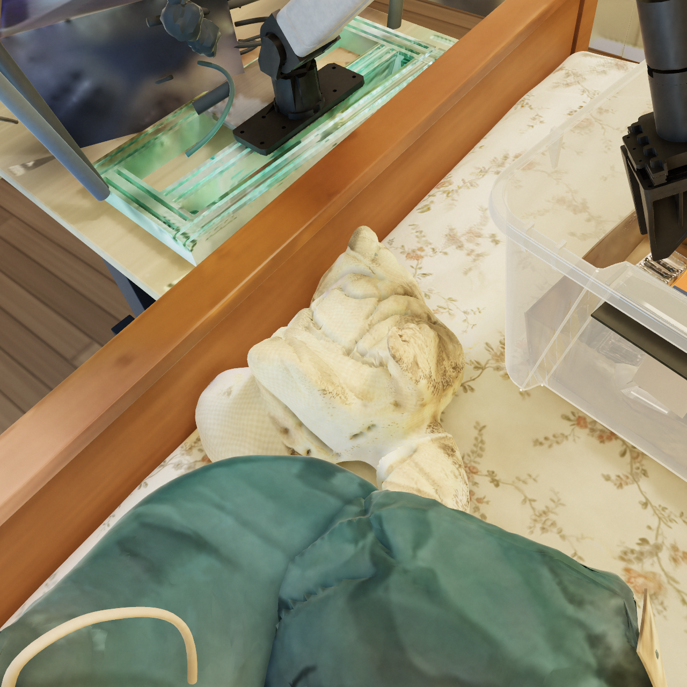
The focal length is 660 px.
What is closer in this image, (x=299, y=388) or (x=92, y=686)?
(x=92, y=686)

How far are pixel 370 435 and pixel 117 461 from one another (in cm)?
26.3

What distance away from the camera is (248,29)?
1164 millimetres

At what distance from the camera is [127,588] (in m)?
0.34

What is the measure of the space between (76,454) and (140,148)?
1.673 feet

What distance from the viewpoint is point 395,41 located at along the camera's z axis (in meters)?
1.02

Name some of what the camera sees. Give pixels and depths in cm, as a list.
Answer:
- crumpled cream cloth (405, 363): 55.8 cm

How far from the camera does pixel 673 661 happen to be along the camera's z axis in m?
0.55

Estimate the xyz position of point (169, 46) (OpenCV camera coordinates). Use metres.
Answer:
(-0.243, -0.414, 0.929)

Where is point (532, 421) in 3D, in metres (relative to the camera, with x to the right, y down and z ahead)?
(0.196, 0.081, 0.690)

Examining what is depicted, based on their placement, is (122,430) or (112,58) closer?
(122,430)

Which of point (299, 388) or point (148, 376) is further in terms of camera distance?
point (148, 376)

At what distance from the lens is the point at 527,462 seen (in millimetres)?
664

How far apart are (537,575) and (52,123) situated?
768 millimetres

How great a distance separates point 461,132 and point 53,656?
0.82 meters

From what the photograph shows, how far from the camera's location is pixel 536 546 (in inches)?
14.55

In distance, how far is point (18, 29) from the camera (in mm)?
864

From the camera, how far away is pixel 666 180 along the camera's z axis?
0.48 meters
